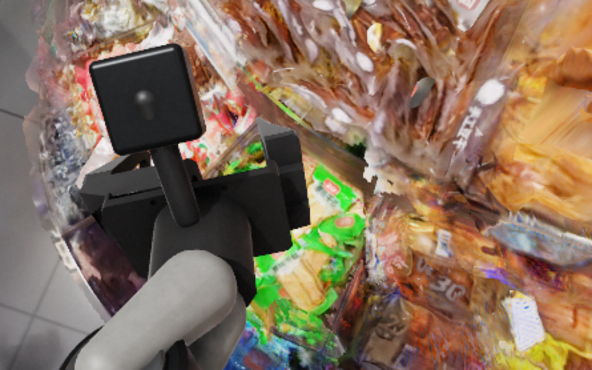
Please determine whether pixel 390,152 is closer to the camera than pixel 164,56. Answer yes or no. No
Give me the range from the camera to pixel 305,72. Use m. 0.36
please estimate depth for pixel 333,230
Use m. 0.54
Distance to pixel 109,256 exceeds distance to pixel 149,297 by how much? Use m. 0.56
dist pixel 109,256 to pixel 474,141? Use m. 0.63
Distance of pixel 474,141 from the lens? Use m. 0.33
